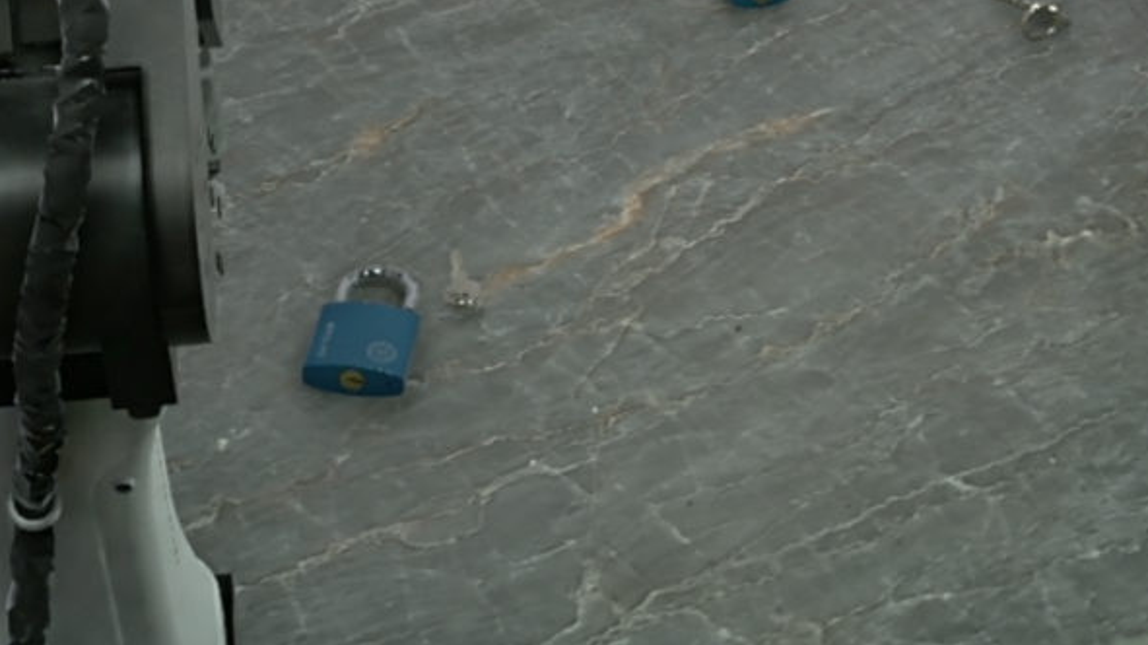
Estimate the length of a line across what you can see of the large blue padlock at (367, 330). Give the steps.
Real size ≈ 3.9 cm
Opposite edges: (318, 317), (417, 345)
Apparent size = sqrt((417 - 318)^2 + (345 - 317)^2) = 103 px
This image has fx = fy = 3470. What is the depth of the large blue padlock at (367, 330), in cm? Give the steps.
Depth = focal length * real size / apparent size = 3470 * 3.9 / 103 = 131.4 cm
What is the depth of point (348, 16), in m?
1.453
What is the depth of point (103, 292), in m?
0.755
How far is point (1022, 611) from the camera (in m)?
1.170
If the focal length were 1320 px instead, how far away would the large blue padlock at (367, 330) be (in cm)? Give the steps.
Depth = focal length * real size / apparent size = 1320 * 3.9 / 103 = 50.0 cm
